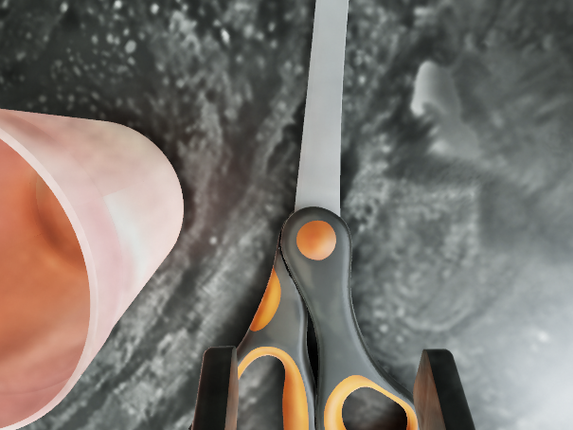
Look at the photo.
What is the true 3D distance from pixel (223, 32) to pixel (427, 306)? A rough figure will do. approximately 5 in
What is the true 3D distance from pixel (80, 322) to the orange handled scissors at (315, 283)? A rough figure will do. approximately 3 in
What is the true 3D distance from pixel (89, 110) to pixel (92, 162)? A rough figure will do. approximately 3 in
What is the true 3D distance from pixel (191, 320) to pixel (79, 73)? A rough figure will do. approximately 4 in
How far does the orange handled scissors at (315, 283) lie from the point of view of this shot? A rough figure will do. approximately 7 in
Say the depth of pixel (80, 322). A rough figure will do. approximately 6 in
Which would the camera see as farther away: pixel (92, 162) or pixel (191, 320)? pixel (191, 320)
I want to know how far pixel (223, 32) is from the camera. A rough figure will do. approximately 7 in
